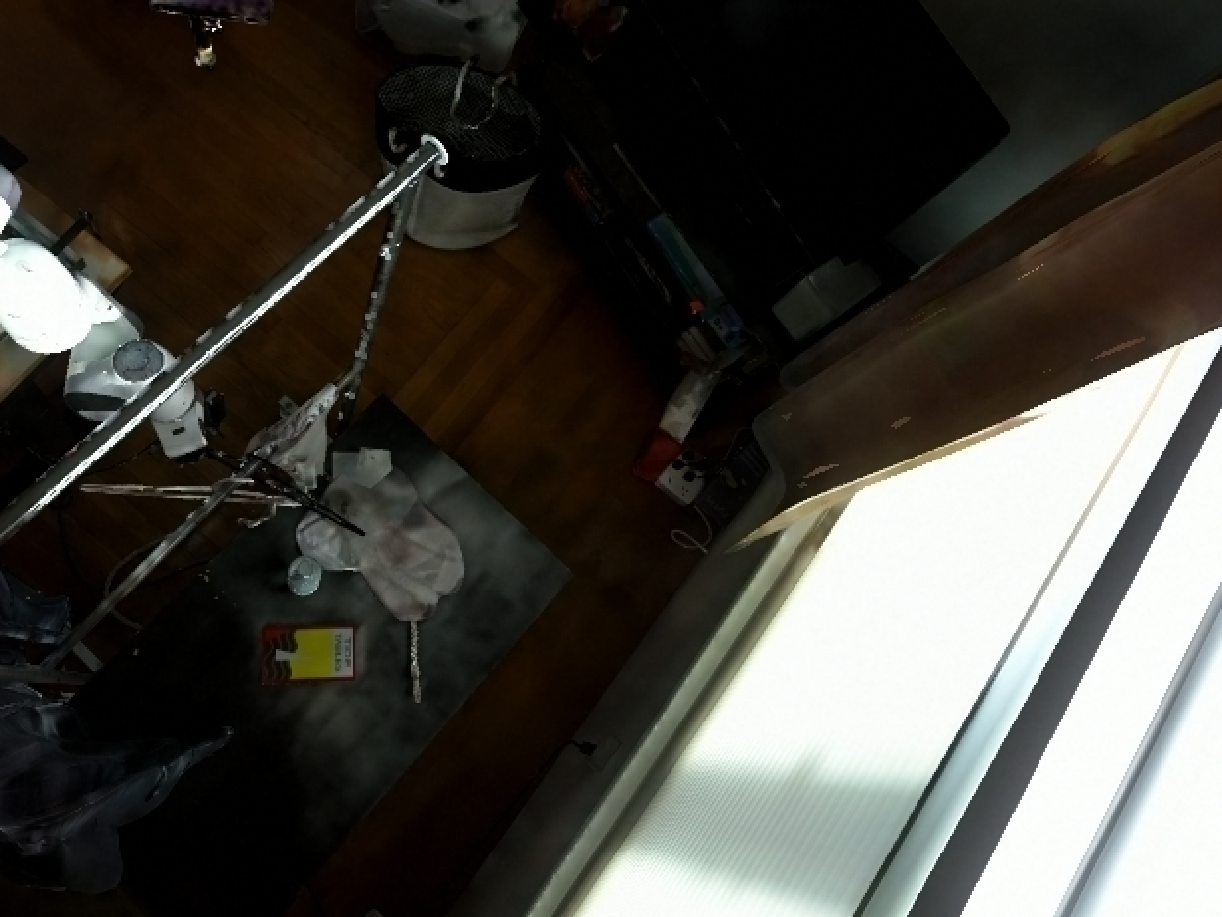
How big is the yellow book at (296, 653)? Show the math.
Real size ≈ 17.7 cm
Opposite edges: (261, 655), (354, 652)
Size in pixels = √((354 − 261)² + (655 − 652)²) = 93 px
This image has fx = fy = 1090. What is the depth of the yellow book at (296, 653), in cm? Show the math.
Distance from the camera = focal length × real size / size in pixels = 1090 × 17.7 / 93 = 207.5 cm
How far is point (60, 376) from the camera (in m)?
2.66
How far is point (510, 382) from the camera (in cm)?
287.4
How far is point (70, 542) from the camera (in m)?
2.55
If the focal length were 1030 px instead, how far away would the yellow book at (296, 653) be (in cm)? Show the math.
Distance from the camera = focal length × real size / size in pixels = 1030 × 17.7 / 93 = 196.0 cm
